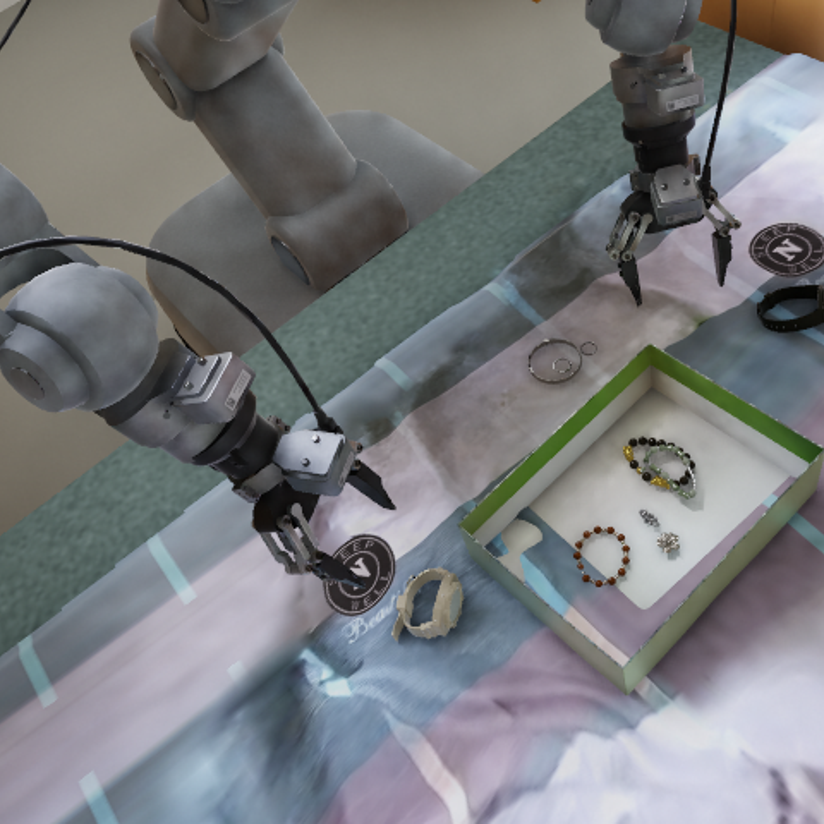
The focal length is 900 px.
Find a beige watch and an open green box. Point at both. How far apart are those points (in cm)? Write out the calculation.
Beige watch: pixel (448, 608), depth ≈ 81.5 cm
Open green box: pixel (663, 399), depth ≈ 93.9 cm
Gap across the image ≈ 29.5 cm
Depth gap = 93.9 − 81.5 = 12.4 cm
Distance = √(gap across the image² + depth gap²) = √(29.5² + 12.4²) = 32.0 cm
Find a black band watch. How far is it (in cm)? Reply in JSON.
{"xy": [781, 328], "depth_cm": 94.9}
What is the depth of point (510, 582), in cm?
81.1
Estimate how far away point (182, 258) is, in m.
1.579
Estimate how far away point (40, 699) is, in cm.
88.4
